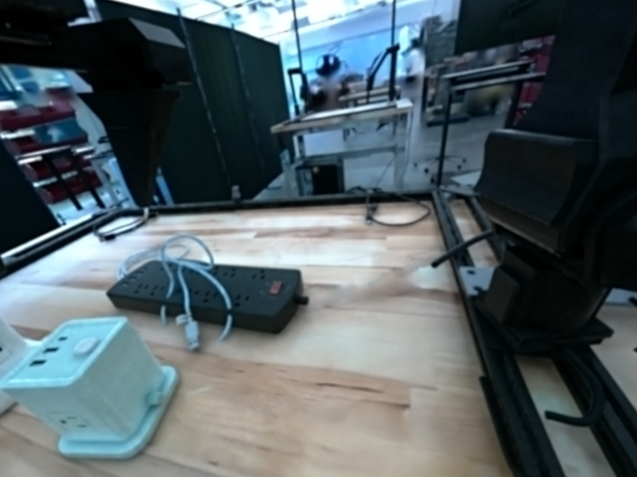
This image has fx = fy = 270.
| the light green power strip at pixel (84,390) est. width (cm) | 12 |
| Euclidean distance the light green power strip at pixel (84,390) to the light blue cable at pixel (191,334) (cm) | 12 |
